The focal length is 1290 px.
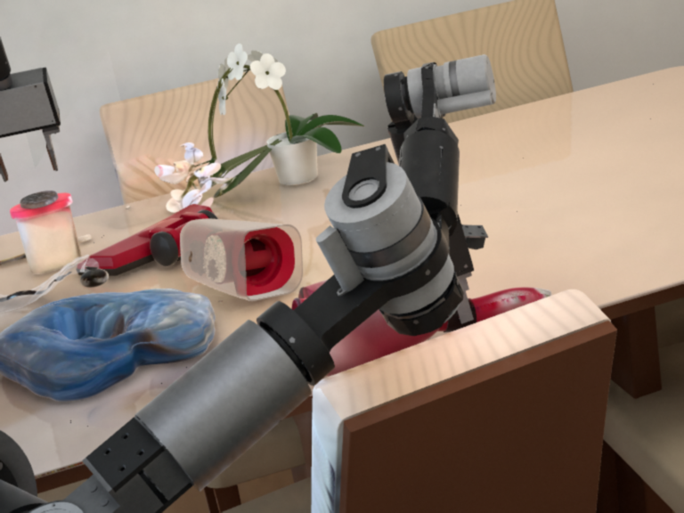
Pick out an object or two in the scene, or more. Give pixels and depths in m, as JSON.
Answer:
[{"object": "red stick vacuum", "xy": [169, 238], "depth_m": 2.040}, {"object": "dark cord", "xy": [20, 298], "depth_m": 2.023}, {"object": "potted white orchid", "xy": [284, 154], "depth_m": 2.316}, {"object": "blue plastic bag", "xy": [55, 342], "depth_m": 1.734}, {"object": "mottled gray disc", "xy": [40, 197], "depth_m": 2.118}]

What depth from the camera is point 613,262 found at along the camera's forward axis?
179.0 cm

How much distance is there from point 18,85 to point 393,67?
874 mm

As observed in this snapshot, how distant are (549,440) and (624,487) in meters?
0.810

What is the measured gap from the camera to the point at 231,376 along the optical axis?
1.074 meters

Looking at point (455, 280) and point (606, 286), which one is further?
point (606, 286)

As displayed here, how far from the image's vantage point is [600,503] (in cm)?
224.1

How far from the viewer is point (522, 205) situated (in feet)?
6.748

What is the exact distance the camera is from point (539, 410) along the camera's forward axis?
4.587ft

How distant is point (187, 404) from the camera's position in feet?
3.498

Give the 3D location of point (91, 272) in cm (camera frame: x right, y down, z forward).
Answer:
(-38.4, 2.5, 197.7)

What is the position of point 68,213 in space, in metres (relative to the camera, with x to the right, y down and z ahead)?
(-0.452, -0.071, 2.128)

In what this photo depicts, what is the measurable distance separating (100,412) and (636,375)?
0.872m

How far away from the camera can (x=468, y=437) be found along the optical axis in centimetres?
136.6

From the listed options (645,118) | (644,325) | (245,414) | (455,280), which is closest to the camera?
(245,414)

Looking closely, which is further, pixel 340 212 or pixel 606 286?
pixel 606 286

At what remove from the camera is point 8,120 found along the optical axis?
1.992 m

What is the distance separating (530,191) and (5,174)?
85.0cm
